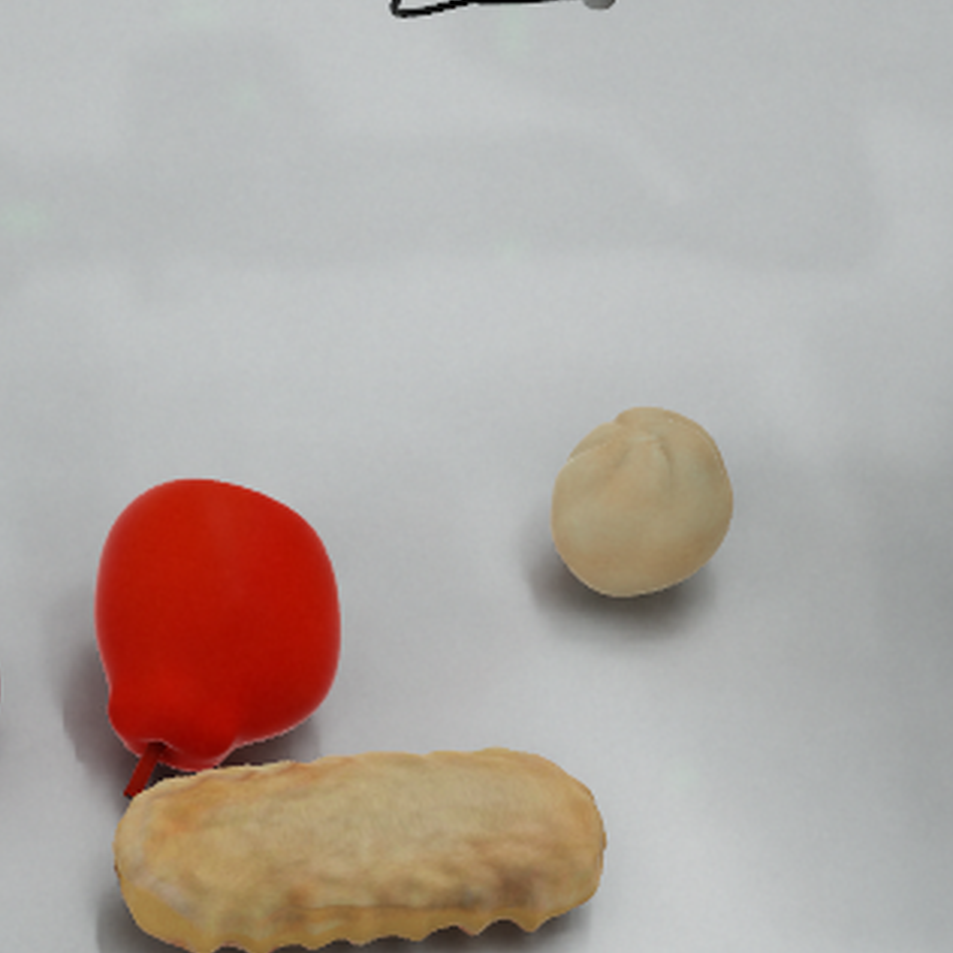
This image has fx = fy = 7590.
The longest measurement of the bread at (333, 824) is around 0.15 metres.
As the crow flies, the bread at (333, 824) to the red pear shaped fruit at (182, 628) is 0.09 metres.
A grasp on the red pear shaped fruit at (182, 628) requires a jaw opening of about 0.08 metres.
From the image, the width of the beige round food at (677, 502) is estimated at 0.06 metres.
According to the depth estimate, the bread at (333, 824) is 2.35 metres from the camera.
